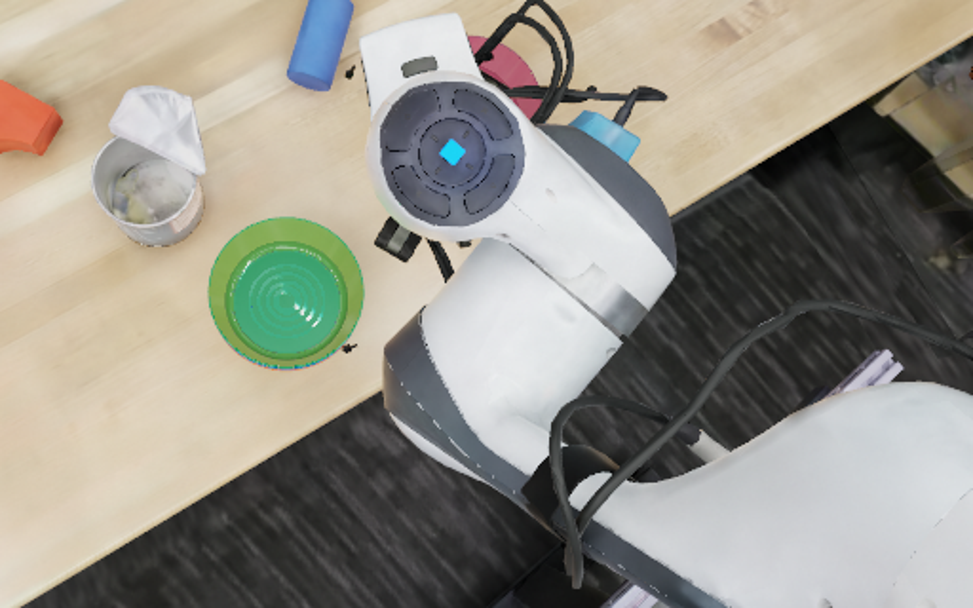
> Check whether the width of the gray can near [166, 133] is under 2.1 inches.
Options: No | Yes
No
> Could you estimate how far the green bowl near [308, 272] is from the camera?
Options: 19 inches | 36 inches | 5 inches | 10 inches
36 inches
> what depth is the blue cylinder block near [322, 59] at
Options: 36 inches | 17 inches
36 inches
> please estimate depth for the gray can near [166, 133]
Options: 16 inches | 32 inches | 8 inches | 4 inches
32 inches
